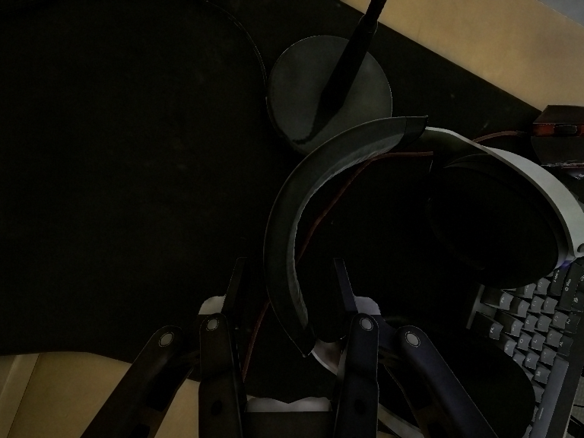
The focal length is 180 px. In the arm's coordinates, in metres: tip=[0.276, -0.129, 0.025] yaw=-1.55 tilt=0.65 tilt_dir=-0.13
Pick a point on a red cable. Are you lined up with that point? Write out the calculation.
Red cable: at (313, 226)
Spot straight below the gripper: (286, 253)
Gap right in the picture ≈ 0.028 m
Gap up in the picture ≈ 0.023 m
Picture right, in the arm's axes = (cos(yaw), sin(yaw)) = (cos(-1.55), sin(-1.55)) = (0.021, -1.000)
Picture up, in the arm's axes = (-sin(yaw), cos(yaw)) = (1.000, 0.021)
Move = gap right · picture right + gap up · picture up = 0.028 · (0.021, -1.000) + 0.023 · (1.000, 0.021) = (0.024, -0.028) m
Goal = tip + move = (0.276, -0.129) + (0.024, -0.028) = (0.300, -0.157) m
Length of the move = √(0.024² + (-0.028)²) = 0.037 m
Lined up (within 0.02 m)? 0.037 ≥ 0.02, so no
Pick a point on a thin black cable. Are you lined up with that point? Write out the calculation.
Thin black cable: at (249, 38)
Spot straight below the gripper: (286, 253)
Gap right in the picture ≈ -0.033 m
Gap up in the picture ≈ 0.189 m
Picture right, in the arm's axes = (cos(yaw), sin(yaw)) = (cos(-1.55), sin(-1.55)) = (0.021, -1.000)
Picture up, in the arm's axes = (-sin(yaw), cos(yaw)) = (1.000, 0.021)
Move = gap right · picture right + gap up · picture up = -0.033 · (0.021, -1.000) + 0.189 · (1.000, 0.021) = (0.188, 0.037) m
Goal = tip + move = (0.276, -0.129) + (0.188, 0.037) = (0.464, -0.092) m
Length of the move = √(0.188² + 0.037²) = 0.192 m
Lined up (within 0.02 m)? 0.192 ≥ 0.02, so no
